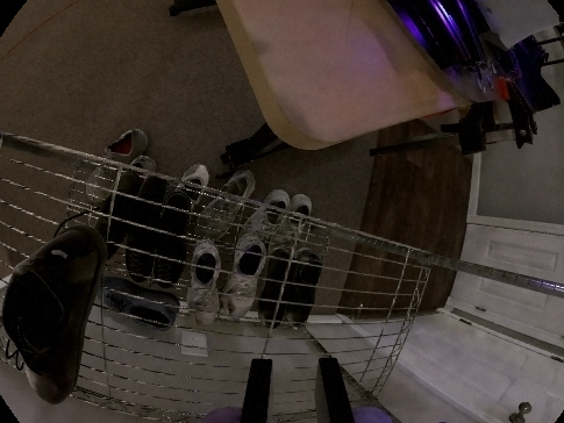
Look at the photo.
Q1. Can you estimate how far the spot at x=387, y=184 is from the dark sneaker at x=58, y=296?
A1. about 1.25 m

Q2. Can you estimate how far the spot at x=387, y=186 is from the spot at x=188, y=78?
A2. about 1.05 m

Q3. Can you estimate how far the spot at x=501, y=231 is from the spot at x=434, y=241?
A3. about 0.61 m

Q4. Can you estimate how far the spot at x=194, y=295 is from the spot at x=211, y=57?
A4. about 0.88 m

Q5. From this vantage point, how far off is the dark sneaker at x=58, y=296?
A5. about 0.13 m

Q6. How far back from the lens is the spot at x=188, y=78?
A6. about 0.75 m

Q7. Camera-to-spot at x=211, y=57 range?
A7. about 0.77 m

